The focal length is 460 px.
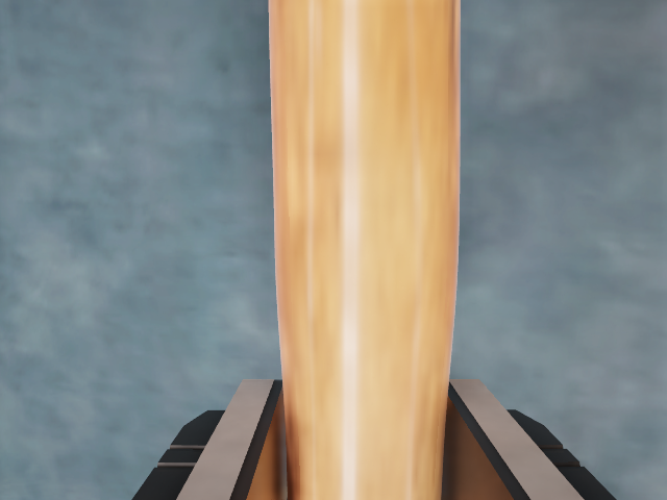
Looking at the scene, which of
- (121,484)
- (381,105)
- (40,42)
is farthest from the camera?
(121,484)

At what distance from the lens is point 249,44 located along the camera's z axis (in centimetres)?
10.6

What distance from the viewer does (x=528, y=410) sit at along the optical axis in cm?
12.4

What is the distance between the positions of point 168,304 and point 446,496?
8.2 centimetres

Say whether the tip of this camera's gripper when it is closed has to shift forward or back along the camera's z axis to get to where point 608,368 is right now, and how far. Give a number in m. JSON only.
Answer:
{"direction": "forward", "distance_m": 0.051}

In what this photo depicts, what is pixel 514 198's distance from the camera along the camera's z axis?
113 millimetres

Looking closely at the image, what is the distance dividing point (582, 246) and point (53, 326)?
0.453 feet

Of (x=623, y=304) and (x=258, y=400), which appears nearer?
(x=258, y=400)

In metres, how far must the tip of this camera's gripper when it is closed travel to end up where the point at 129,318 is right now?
0.078

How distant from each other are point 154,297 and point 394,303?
83 millimetres

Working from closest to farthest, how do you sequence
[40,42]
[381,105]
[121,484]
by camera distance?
[381,105], [40,42], [121,484]

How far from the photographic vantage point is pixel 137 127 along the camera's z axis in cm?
11.1

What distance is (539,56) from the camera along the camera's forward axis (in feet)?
0.348

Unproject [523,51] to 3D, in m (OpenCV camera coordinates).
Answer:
(0.044, -0.046, 0.106)

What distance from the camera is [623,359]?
0.121 metres

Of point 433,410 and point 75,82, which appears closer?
point 433,410

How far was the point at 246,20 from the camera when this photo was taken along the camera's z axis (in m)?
0.105

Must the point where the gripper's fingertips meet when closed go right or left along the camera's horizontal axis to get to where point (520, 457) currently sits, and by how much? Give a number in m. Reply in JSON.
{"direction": "right", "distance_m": 0.016}

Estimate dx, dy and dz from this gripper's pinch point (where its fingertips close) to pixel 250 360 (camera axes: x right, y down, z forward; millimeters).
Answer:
(-26, -2, 52)

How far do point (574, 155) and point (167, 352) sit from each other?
115mm

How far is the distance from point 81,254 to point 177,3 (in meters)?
0.065

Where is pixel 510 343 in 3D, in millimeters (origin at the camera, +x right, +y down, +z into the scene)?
(46, 24, 121)

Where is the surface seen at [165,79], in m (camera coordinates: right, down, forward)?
(-0.040, -0.040, 0.108)

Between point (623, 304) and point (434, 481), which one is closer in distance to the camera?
point (434, 481)

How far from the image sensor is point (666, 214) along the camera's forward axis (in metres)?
0.113

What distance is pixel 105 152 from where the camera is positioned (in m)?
0.112

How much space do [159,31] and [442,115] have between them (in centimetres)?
8.1
